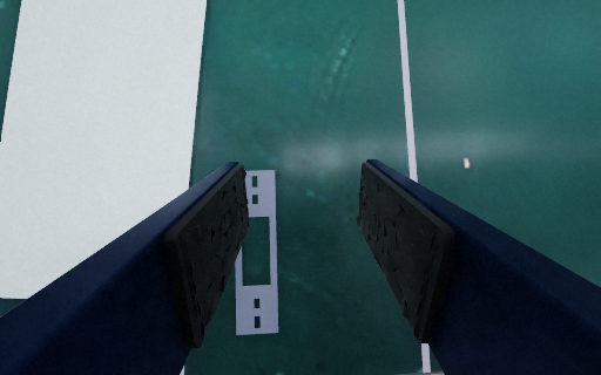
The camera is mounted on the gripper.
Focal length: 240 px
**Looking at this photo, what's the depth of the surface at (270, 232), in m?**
0.124 metres

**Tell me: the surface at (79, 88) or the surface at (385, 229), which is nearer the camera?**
the surface at (385, 229)

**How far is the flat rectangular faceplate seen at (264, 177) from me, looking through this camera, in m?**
0.125 metres

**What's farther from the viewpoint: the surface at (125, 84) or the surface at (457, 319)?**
the surface at (125, 84)

